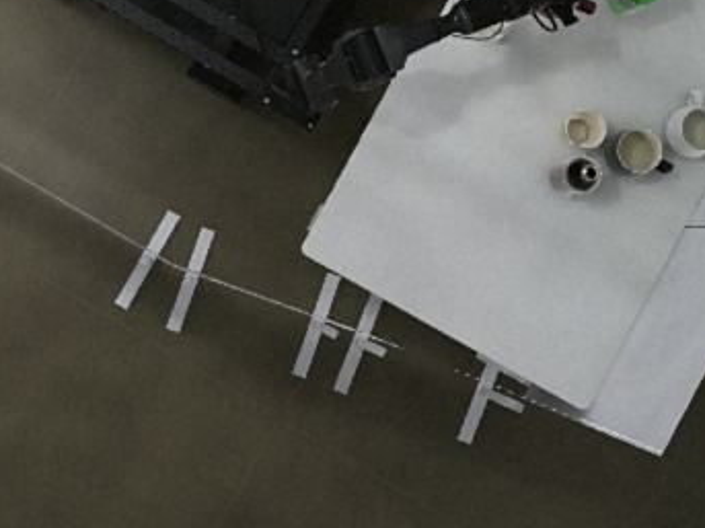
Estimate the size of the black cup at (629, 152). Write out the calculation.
Actual span ≈ 10.5 cm
Edge pixels: (604, 156), (661, 148)
Span in pixels = √((661 - 604)² + (156 - 148)²) = 58 px
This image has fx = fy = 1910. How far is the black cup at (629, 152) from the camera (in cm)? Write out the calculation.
Depth = focal length · actual span / span in pixels = 1910 · 10.5 / 58 = 345.8 cm
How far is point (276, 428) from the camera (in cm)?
426.6
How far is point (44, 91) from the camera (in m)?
4.330
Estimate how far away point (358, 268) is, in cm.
354.3
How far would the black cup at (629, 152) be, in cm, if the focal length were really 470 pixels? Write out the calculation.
Depth = focal length · actual span / span in pixels = 470 · 10.5 / 58 = 85.1 cm
